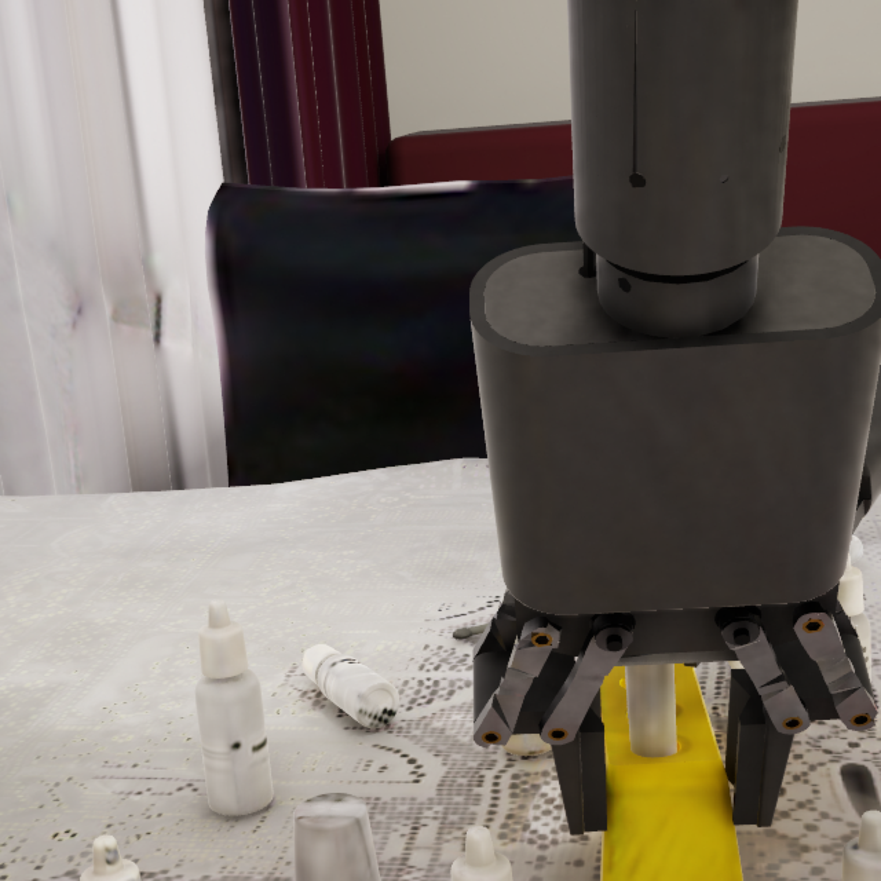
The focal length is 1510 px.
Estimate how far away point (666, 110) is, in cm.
30.0
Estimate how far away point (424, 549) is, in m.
0.901
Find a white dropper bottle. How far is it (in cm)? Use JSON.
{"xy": [227, 757], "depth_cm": 58.4}
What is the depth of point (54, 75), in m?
1.742
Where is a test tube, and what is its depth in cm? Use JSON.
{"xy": [650, 702], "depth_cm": 49.6}
